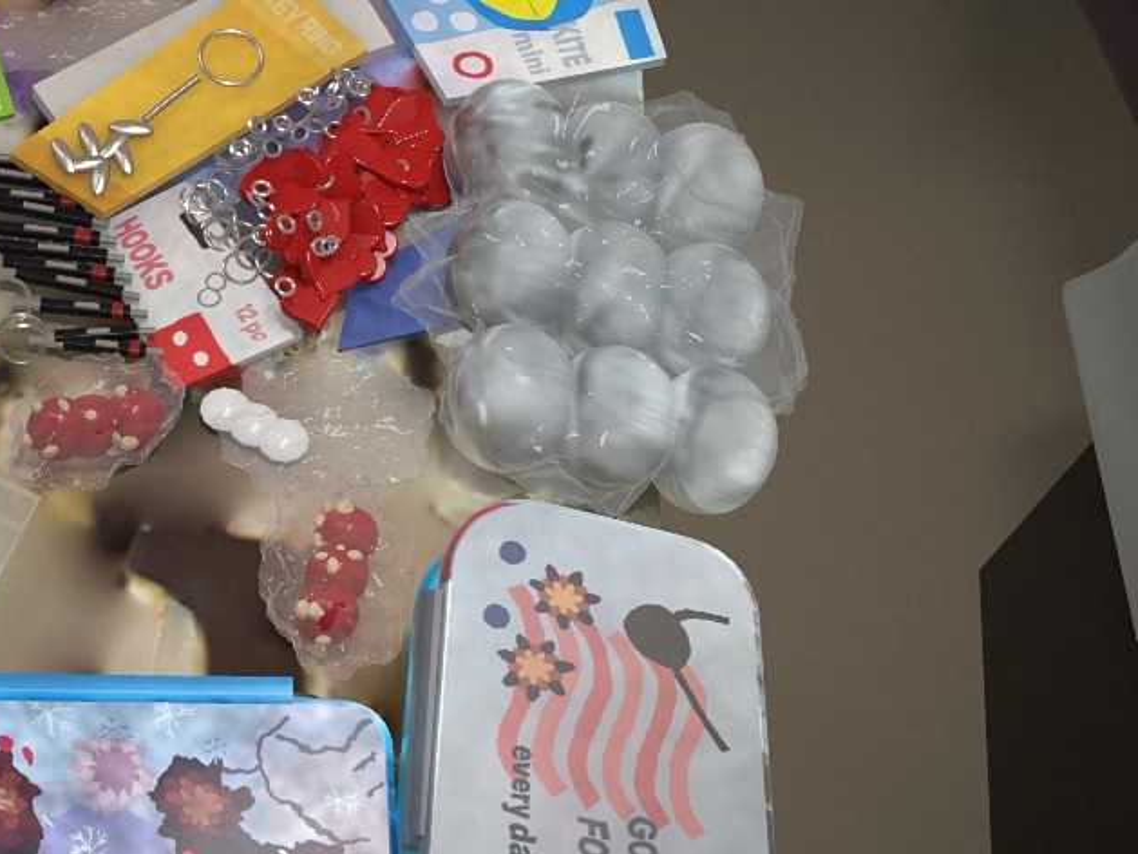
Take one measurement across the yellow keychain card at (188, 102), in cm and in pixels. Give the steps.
Physical size ≈ 5.8 cm
Endpoints: (155, 50), (218, 149)
Size in the image = √((218 − 155)² + (149 − 50)²) = 117 px
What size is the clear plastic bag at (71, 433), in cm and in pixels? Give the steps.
Physical size ≈ 8.6 cm
Endpoints: (9, 472), (172, 371)
Size in the image = √((172 − 9)² + (472 − 371)²) = 192 px
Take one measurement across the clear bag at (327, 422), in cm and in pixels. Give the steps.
Physical size ≈ 10.7 cm
Endpoints: (203, 418), (434, 426)
Size in the image = √((434 − 203)² + (426 − 418)²) = 231 px
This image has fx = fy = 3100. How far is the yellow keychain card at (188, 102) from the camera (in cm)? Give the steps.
Depth = focal length × physical size / size in the image = 3100 × 5.8 / 117 = 153.7 cm
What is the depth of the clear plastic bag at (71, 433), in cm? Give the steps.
Depth = focal length × physical size / size in the image = 3100 × 8.6 / 192 = 138.9 cm
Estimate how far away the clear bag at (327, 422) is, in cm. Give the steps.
Depth = focal length × physical size / size in the image = 3100 × 10.7 / 231 = 143.6 cm
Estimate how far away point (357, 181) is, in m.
1.458
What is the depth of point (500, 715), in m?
1.259
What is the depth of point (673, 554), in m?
1.296
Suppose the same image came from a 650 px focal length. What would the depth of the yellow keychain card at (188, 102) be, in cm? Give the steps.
Depth = focal length × physical size / size in the image = 650 × 5.8 / 117 = 32.2 cm
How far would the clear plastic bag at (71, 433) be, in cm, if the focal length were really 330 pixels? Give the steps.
Depth = focal length × physical size / size in the image = 330 × 8.6 / 192 = 14.8 cm
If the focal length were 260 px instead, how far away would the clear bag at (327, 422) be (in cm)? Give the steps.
Depth = focal length × physical size / size in the image = 260 × 10.7 / 231 = 12.0 cm
